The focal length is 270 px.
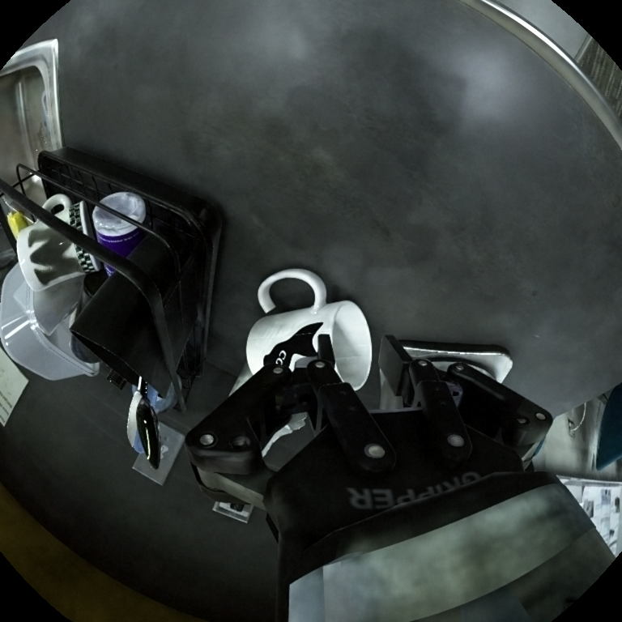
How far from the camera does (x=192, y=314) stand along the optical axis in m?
0.28

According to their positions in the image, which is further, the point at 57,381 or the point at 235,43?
the point at 57,381

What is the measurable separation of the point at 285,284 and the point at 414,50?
0.24 metres

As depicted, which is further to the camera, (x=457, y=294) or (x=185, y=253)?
(x=457, y=294)

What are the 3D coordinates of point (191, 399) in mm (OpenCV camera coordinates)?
(-234, 173, 475)

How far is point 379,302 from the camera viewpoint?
0.866ft

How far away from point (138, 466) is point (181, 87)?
1.801 feet

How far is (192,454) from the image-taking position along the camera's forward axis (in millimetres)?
66

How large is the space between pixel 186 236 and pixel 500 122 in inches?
11.36

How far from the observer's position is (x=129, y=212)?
0.18 m

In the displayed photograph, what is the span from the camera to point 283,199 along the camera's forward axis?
0.690ft

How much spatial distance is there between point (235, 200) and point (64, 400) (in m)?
0.53

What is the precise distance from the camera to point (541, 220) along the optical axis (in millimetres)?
145

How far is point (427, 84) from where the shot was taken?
0.372 ft

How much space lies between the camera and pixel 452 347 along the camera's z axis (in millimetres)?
266

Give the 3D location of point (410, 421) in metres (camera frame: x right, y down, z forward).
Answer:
(0.034, 0.038, 0.084)

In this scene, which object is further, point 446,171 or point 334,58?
point 446,171
